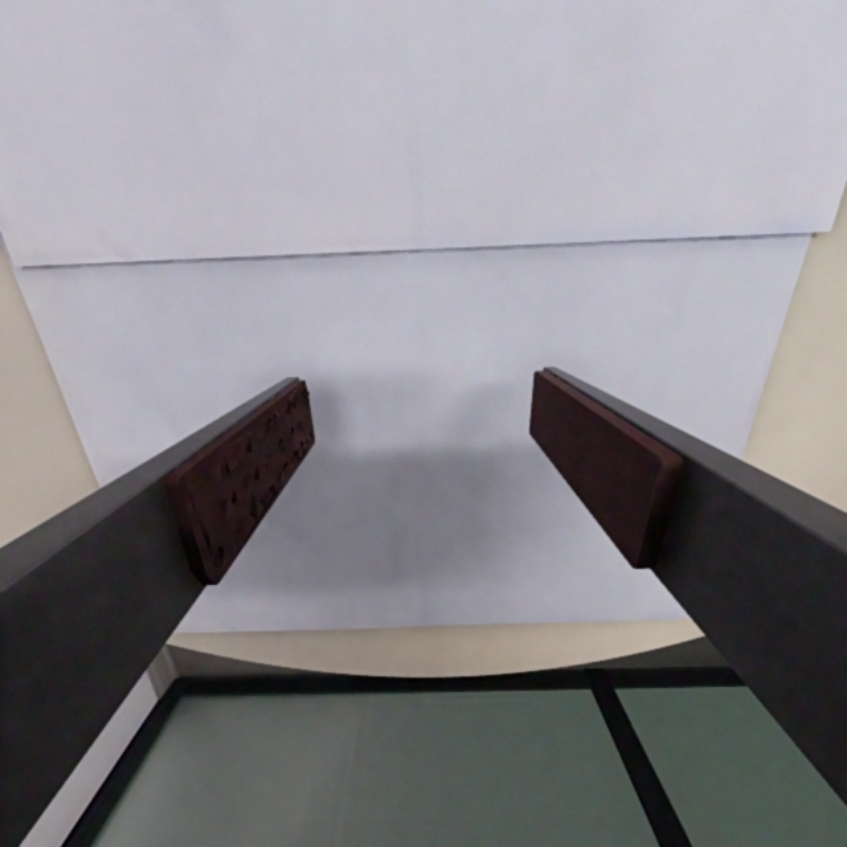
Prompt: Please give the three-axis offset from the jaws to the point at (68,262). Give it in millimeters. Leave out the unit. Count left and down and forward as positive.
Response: [+127, -41, +42]

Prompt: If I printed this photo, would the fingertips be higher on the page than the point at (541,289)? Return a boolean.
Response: false

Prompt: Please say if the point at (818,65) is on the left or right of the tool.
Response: right

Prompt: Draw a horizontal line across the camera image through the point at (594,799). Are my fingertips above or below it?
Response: above

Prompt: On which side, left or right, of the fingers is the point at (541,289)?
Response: right

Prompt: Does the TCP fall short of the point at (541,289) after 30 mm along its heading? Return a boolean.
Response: true

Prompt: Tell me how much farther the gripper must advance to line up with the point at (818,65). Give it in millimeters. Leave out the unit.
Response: 43

